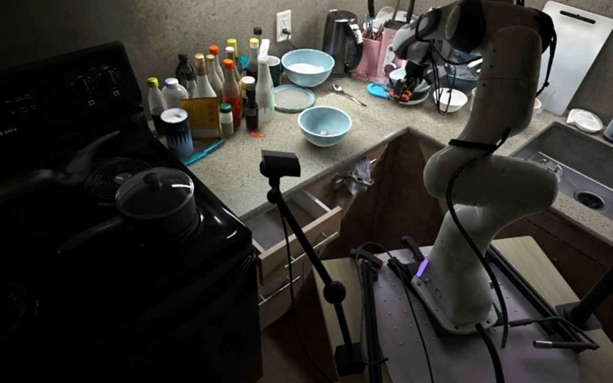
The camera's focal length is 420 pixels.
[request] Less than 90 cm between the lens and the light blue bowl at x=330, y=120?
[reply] no
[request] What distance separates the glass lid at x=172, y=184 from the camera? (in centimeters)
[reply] 106 cm
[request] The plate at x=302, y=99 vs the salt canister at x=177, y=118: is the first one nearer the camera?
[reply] no
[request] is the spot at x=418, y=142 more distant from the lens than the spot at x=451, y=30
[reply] yes
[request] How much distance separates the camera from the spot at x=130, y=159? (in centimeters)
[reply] 129 cm
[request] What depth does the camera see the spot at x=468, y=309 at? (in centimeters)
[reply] 95 cm
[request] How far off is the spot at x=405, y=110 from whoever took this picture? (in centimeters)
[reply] 165 cm
